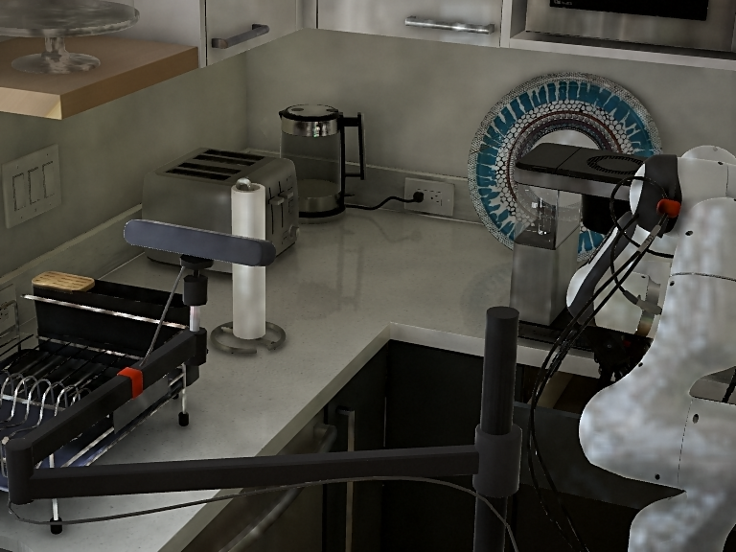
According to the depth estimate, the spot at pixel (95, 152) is 2.64m from the camera.
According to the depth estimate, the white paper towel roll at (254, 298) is 2.37m from the camera.
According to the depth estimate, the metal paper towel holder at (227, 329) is 2.44m from the camera.
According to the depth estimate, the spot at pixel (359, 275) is 2.74m from the camera.
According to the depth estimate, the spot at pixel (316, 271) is 2.76m from the camera.
